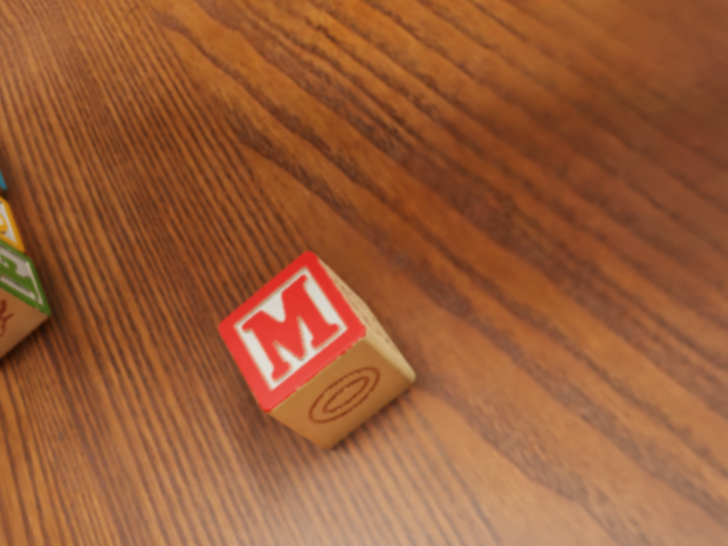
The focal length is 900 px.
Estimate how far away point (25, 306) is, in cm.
28.8
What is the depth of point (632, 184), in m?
0.21
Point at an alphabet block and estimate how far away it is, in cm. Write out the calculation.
Location: (307, 339)
Edges: (260, 288), (364, 421)
Apparent size = √((364 − 260)² + (421 − 288)²) = 169 px
Real size ≈ 4.1 cm
Depth = focal length × real size / apparent size = 900 × 4.1 / 169 = 21.8 cm
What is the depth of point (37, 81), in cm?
35.1
